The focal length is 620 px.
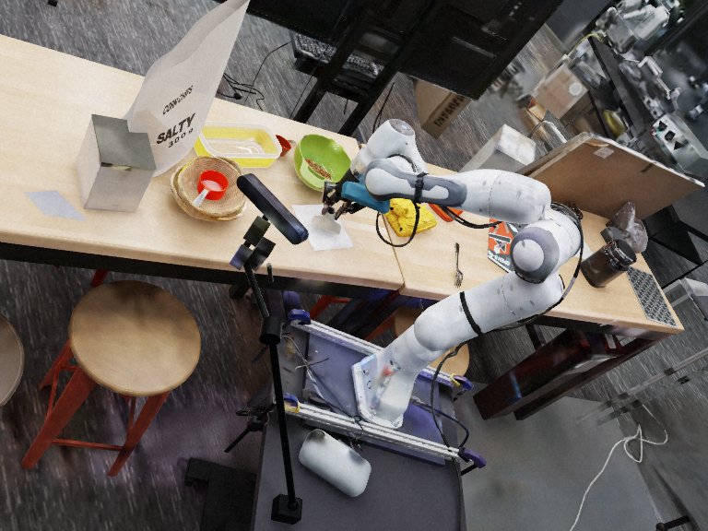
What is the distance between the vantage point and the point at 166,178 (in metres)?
1.532

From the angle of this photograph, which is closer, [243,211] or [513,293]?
[513,293]

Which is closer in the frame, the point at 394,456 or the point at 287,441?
the point at 287,441

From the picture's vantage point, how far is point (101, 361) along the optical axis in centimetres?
151.3

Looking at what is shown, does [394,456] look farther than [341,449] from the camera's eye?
Yes

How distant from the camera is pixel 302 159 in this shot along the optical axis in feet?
5.691

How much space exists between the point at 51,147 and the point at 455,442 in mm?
1334

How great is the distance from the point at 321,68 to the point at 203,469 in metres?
1.839

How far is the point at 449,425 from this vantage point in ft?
6.054

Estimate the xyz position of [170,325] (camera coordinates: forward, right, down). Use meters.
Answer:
(1.674, -0.500, 0.164)

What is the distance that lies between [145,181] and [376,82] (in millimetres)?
1811

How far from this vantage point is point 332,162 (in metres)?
1.895

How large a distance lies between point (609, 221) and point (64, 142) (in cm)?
230.0

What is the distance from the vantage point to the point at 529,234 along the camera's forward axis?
1259mm

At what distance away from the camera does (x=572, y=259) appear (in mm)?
2458

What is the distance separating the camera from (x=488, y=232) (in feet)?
7.308

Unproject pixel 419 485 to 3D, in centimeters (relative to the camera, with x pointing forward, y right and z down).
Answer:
(165.6, 17.7, 59.2)
